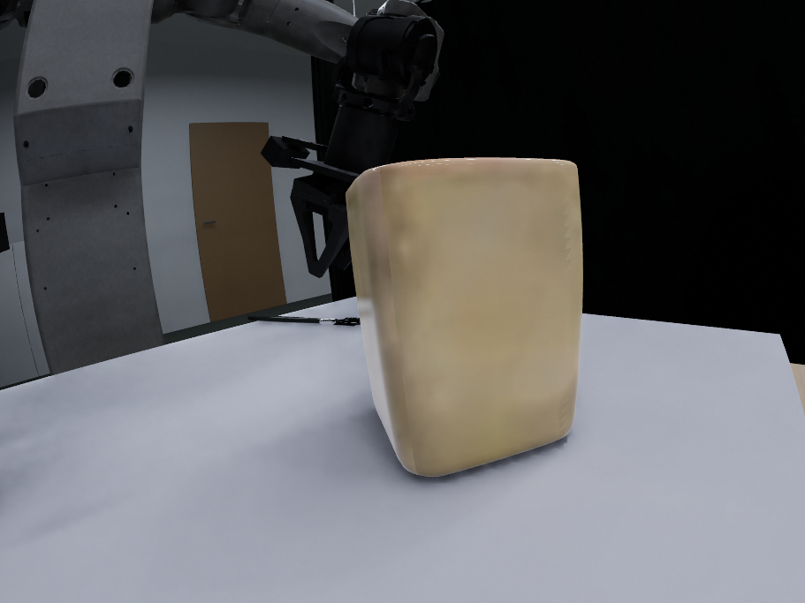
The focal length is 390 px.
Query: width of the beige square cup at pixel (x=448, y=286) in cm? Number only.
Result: 8.4
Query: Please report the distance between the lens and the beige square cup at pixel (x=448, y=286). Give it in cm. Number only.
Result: 11.4
